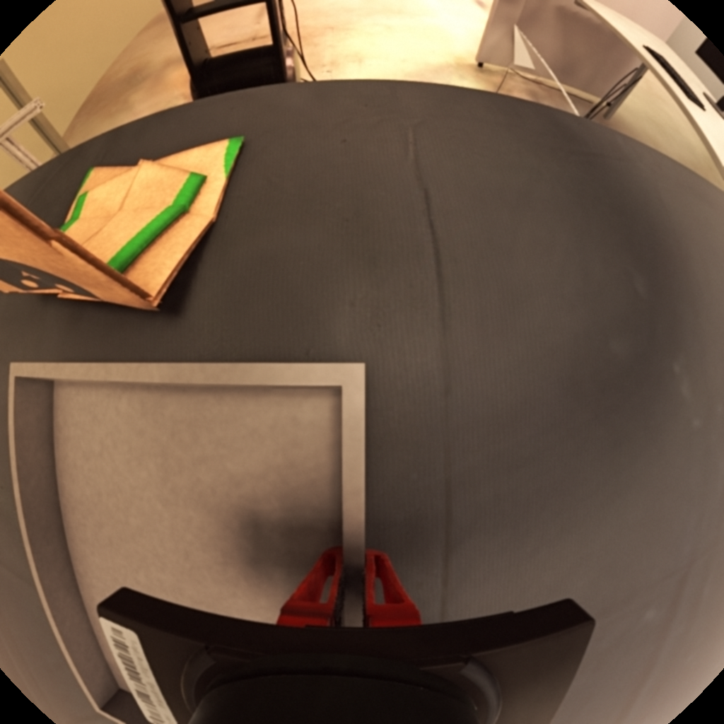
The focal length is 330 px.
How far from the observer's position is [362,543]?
0.348ft

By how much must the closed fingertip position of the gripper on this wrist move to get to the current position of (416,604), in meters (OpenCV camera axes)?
(0.034, 0.053, 0.019)

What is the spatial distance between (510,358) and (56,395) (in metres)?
0.28

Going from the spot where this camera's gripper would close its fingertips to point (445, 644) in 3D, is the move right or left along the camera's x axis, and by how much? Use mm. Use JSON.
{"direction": "right", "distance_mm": 19}

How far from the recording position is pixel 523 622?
4.6 cm

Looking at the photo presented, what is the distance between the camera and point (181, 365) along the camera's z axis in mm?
114

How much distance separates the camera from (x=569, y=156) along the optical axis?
0.20m

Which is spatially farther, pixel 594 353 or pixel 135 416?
pixel 594 353

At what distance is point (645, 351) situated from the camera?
0.563 ft

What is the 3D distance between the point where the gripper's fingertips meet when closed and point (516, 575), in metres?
0.11

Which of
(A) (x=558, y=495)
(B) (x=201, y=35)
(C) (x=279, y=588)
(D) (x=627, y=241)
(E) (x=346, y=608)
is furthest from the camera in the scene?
(B) (x=201, y=35)

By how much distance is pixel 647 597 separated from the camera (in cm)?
14.3

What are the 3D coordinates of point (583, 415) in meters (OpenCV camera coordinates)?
(0.134, 0.032, 0.165)

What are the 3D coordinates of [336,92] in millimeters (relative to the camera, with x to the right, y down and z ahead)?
(-20, -215, 199)

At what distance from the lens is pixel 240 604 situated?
13.4 centimetres

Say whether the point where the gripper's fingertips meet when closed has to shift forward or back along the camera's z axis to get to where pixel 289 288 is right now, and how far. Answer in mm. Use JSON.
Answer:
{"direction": "forward", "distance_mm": 44}

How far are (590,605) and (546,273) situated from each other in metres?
0.23

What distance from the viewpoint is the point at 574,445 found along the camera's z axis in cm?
16.2

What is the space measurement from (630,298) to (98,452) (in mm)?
364

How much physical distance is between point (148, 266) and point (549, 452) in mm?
244

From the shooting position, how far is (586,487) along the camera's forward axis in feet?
0.52

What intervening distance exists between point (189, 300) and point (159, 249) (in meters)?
0.04

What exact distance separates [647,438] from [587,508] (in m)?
0.07

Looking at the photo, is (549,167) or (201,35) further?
(201,35)

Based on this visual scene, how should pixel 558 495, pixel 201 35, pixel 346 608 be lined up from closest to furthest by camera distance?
pixel 346 608, pixel 558 495, pixel 201 35

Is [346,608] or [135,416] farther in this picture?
[135,416]

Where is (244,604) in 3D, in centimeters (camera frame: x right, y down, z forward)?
(-6.3, 13.0, 13.4)
